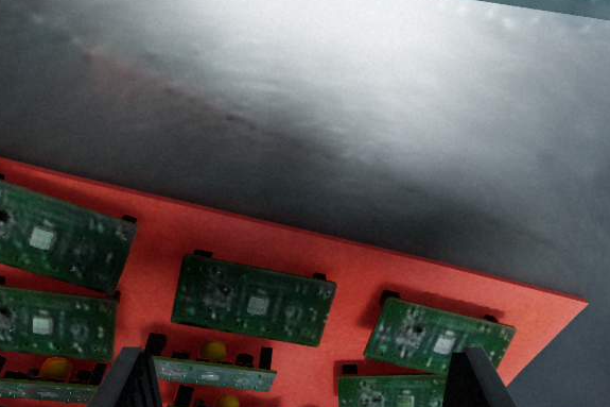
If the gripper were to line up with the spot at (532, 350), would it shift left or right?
I'm going with right.
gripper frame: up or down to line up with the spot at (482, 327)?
Move down.
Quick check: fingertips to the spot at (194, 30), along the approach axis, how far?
4.1 cm.
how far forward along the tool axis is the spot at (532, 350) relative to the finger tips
Looks like 5.6 cm.
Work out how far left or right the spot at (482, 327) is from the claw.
That's 7.1 cm to the right.
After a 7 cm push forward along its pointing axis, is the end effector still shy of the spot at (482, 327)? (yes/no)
No.
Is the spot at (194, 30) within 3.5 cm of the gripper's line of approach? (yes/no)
No.
